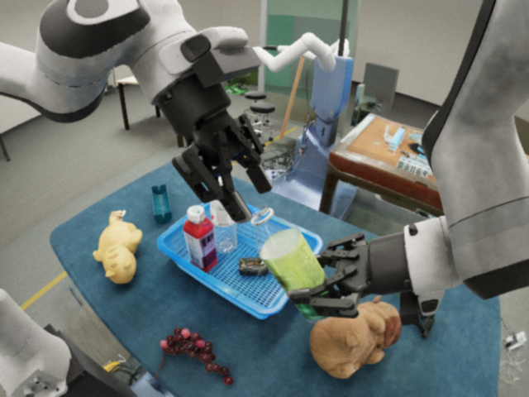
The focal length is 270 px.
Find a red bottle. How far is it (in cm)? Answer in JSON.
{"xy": [194, 234], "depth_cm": 57.1}
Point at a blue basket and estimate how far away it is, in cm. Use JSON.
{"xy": [208, 279], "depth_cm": 52.3}
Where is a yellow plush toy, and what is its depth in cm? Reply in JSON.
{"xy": [120, 270], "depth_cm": 55.7}
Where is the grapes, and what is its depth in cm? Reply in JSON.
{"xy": [183, 335], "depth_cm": 45.4}
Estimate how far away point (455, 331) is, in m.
0.504
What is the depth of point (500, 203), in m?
0.139
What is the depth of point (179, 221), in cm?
66.3
